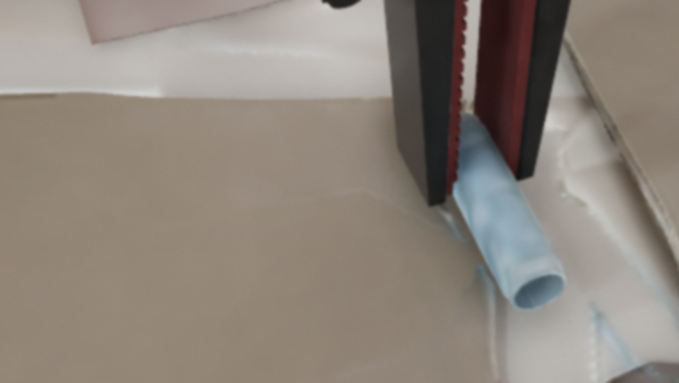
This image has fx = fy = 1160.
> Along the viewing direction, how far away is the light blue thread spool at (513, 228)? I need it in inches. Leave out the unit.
10.7
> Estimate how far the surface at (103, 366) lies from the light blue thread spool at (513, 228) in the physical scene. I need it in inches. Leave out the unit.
4.1
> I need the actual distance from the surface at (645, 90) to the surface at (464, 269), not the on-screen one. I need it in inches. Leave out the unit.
3.3
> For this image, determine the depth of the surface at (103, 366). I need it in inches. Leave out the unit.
11.1
